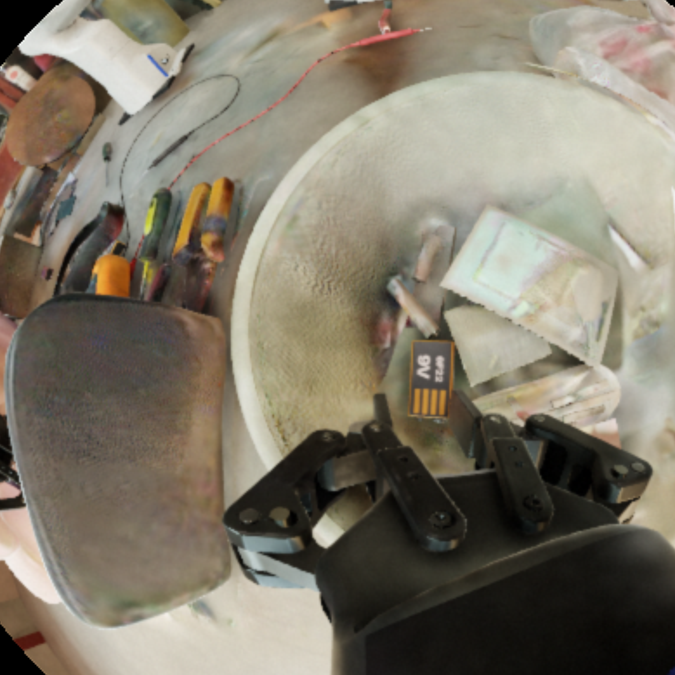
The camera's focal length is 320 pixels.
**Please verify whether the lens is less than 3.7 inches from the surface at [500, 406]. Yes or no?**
no

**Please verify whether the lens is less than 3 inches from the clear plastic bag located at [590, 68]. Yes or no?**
no

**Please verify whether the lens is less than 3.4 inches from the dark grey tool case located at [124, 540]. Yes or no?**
no

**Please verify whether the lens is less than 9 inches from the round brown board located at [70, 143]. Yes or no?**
no

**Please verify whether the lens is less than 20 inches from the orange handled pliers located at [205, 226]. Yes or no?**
yes

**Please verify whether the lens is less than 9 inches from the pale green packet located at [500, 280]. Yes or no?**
yes

